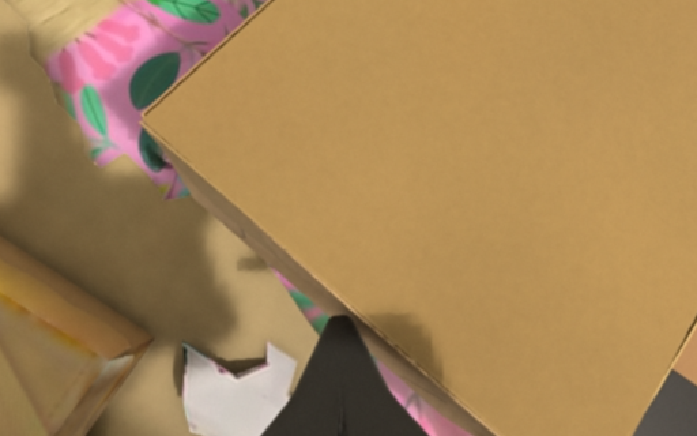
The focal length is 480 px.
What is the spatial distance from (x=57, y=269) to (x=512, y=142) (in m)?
0.213

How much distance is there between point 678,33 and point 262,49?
0.101 metres

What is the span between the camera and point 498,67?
0.340 ft

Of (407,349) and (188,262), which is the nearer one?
(407,349)

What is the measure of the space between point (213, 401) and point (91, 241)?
0.310 feet

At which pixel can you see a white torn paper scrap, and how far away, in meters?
(251,395), 0.217 meters

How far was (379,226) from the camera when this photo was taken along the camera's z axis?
0.305 feet

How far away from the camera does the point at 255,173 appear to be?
9.0 cm

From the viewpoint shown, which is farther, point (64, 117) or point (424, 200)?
point (64, 117)

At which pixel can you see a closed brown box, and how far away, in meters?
(445,191), 0.097 meters

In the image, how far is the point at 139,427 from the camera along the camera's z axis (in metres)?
0.220

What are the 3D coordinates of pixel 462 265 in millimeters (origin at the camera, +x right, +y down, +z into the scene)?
(22, 9, 95)

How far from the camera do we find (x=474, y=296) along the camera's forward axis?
0.094m

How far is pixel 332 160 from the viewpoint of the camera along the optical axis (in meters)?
0.093

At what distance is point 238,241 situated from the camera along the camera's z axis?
0.237m

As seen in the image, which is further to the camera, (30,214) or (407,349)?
(30,214)

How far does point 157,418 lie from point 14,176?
132 millimetres

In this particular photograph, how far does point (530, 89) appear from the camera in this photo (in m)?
0.104

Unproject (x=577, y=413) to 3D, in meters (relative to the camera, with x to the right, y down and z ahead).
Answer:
(0.044, 0.037, 0.094)
